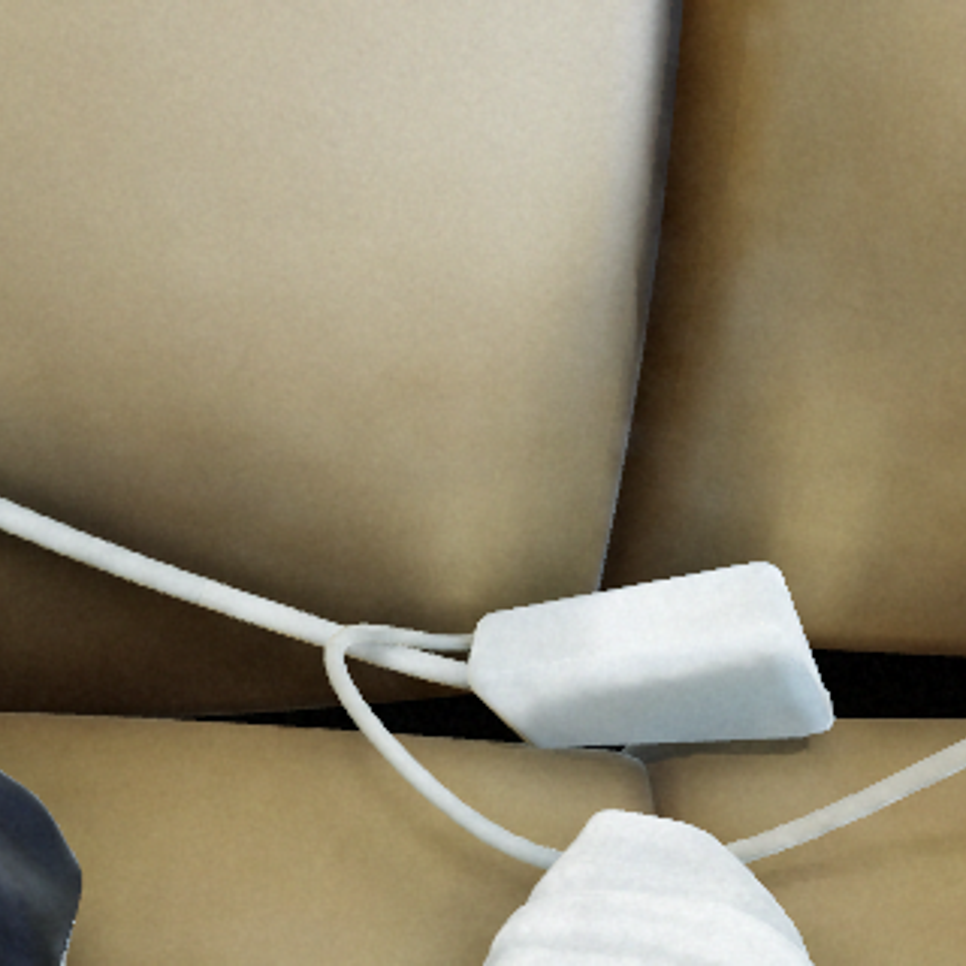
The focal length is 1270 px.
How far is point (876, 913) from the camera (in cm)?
23.9
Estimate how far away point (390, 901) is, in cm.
24.7
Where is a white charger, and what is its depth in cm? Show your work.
Pixel: (535, 665)
Opposite edges: (486, 705), (808, 643)
Apparent size = √((808 − 486)² + (705 − 643)²) = 328 px
Real size ≈ 7.4 cm
Depth = focal length × real size ÷ apparent size = 1270 × 7.4 ÷ 328 = 28.7 cm
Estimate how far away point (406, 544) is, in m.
0.304
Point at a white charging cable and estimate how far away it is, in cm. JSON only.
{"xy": [892, 786], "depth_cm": 20.8}
